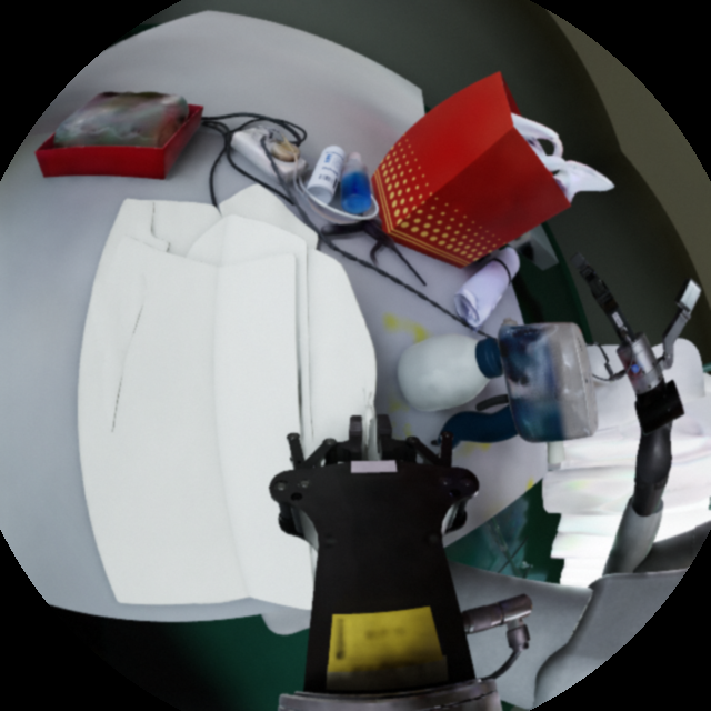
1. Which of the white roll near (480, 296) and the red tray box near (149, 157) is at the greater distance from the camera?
the white roll
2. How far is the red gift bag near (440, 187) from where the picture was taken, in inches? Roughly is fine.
11 in
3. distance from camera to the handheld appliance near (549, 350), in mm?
188 mm
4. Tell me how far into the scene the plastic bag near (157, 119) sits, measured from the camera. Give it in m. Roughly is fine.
0.18 m
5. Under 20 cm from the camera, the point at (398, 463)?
yes
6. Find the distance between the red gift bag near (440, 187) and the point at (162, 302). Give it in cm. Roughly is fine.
34 cm
